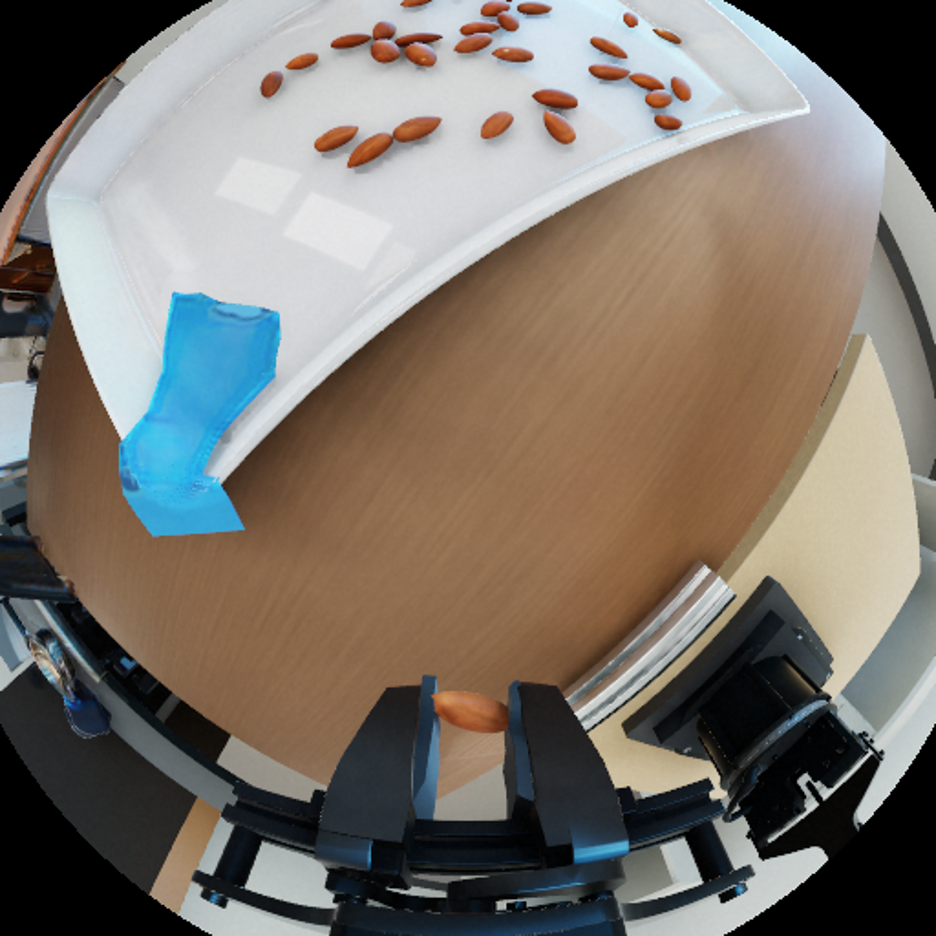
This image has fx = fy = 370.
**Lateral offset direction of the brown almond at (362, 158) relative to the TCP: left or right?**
left

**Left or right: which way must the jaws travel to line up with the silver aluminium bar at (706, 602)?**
right

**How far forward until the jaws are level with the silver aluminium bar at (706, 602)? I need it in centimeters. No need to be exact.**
approximately 6 cm

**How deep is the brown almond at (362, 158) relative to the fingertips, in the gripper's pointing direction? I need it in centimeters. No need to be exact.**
approximately 7 cm

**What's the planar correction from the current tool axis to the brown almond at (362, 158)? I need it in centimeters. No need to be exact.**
left: 4 cm; up: 18 cm

